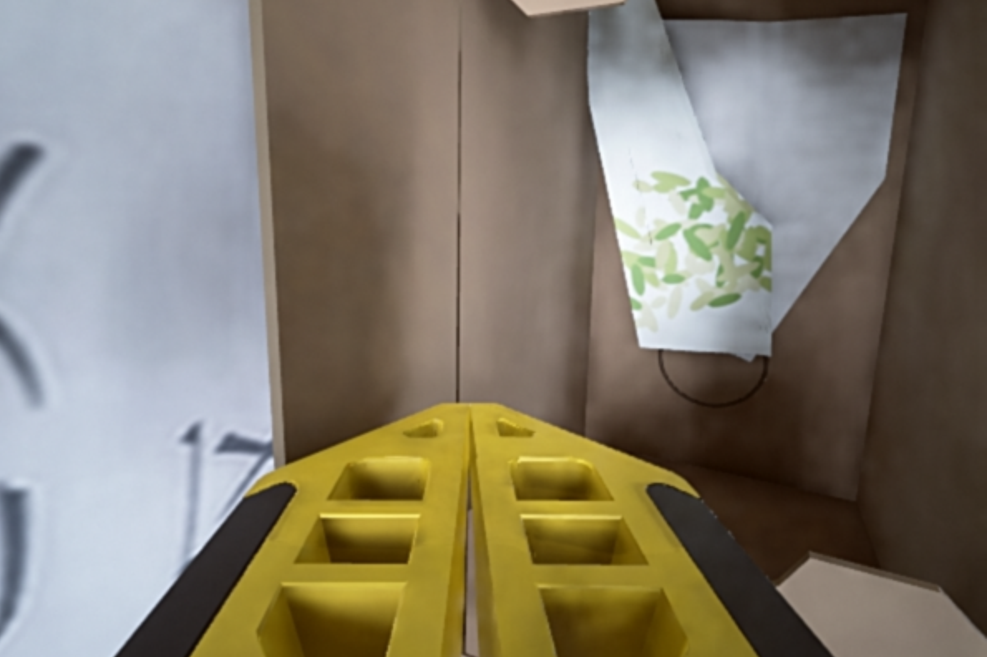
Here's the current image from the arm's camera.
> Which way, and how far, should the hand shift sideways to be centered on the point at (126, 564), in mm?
The side-to-side move that centers the gripper on the point at (126, 564) is 93 millimeters to the left.
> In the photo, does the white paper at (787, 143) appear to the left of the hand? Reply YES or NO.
NO
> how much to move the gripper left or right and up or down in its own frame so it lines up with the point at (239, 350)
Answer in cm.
In the gripper's frame, pointing the fingers straight at the point at (239, 350) calls for a shift of 7 centimeters to the left and 3 centimeters down.
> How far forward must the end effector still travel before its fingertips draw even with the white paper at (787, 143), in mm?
Looking down the gripper's axis, the fingertips are behind the white paper at (787, 143) by 130 millimeters.
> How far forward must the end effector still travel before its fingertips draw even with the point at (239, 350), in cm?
The gripper's remaining advance to be level with the point at (239, 350) is 6 centimeters.
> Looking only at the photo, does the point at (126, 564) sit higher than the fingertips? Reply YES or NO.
NO.
